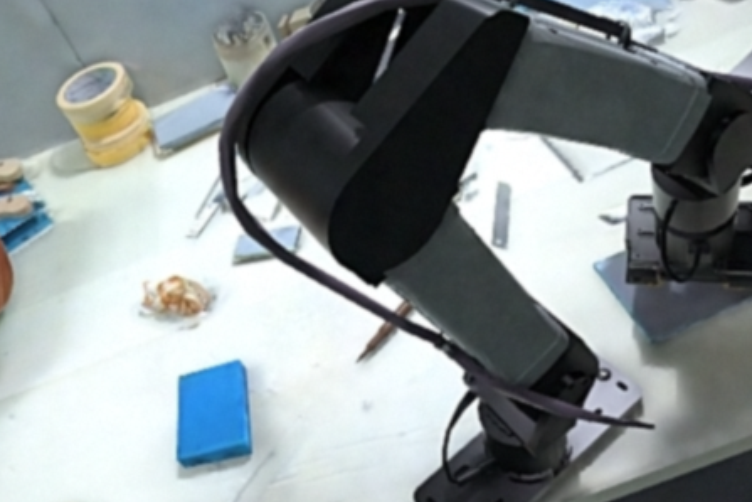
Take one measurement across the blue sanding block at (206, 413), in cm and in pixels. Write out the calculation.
Physical size: about 7.1 cm
Opposite edges: (178, 416), (248, 410)
Size in the image = sqrt((248 - 178)^2 + (416 - 410)^2) = 70 px
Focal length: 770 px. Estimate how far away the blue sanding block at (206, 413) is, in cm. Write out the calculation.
Distance = focal length * physical size / size in the image = 770 * 7.1 / 70 = 78.1 cm
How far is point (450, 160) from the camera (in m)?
0.33
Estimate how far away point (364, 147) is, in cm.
30.4
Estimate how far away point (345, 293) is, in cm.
44.6
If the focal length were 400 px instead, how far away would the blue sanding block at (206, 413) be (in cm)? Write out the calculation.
Distance = focal length * physical size / size in the image = 400 * 7.1 / 70 = 40.6 cm
